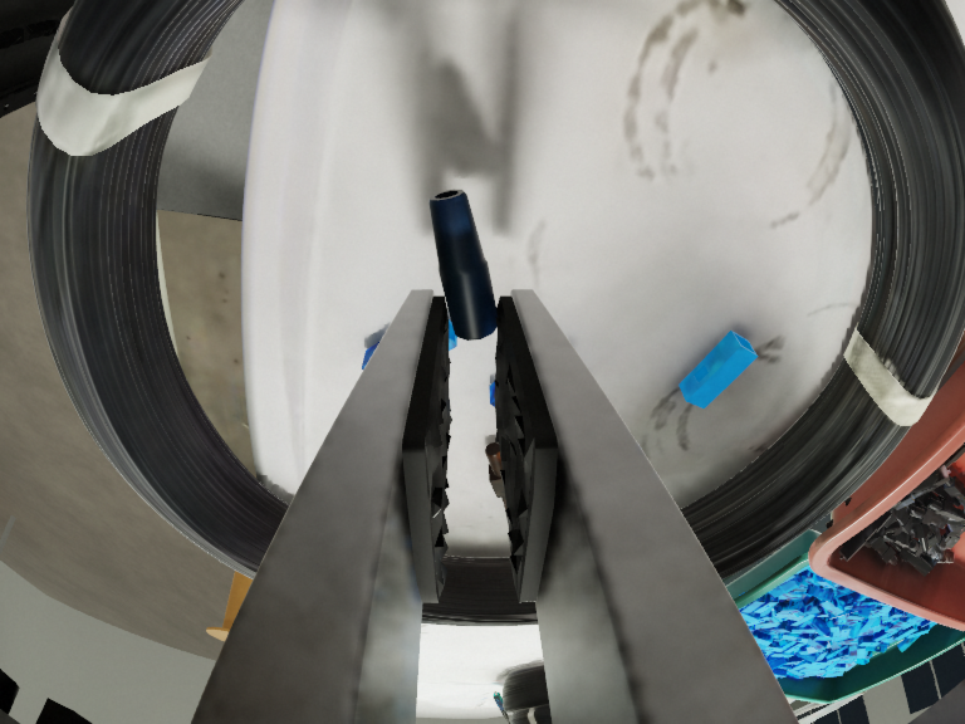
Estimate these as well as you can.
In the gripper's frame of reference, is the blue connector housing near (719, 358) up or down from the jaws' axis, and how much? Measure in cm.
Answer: down 1.9
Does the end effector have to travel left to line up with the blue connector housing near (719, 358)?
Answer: no
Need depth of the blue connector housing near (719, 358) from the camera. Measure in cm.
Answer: 12.6
